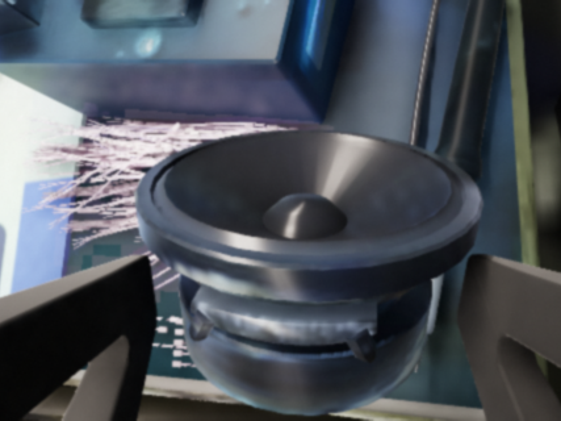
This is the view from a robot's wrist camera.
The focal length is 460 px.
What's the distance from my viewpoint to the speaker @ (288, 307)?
From the lens, the speaker @ (288, 307) is about 6.5 cm away.

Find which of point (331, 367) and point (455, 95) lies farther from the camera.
Between point (455, 95) and point (331, 367), the one that lies farther from the camera is point (455, 95).

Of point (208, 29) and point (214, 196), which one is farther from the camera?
Between point (214, 196) and point (208, 29), the one lying at greater depth is point (208, 29).

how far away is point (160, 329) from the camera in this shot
Along the camera's viewing axis, point (160, 329) is 27.2 cm out.

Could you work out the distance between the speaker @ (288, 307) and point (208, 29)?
The speaker @ (288, 307) and point (208, 29) are 18.1 cm apart.

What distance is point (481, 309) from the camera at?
From the viewpoint of this photo, point (481, 309) is 7.4 cm away.

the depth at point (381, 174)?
The z-distance from the camera to point (381, 174) is 9.2 cm.

